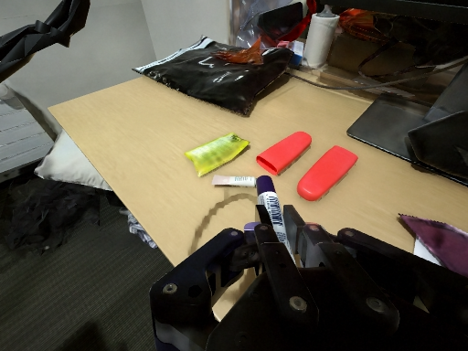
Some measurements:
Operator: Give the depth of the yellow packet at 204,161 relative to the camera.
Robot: Approximately 30.7 centimetres.
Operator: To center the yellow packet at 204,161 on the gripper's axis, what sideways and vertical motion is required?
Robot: Left by 7.8 centimetres / up by 1.7 centimetres.
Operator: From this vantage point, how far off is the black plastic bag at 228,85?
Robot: Approximately 44.1 centimetres.
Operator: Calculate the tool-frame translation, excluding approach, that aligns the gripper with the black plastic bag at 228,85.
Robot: Left by 4.4 centimetres / up by 15.4 centimetres.
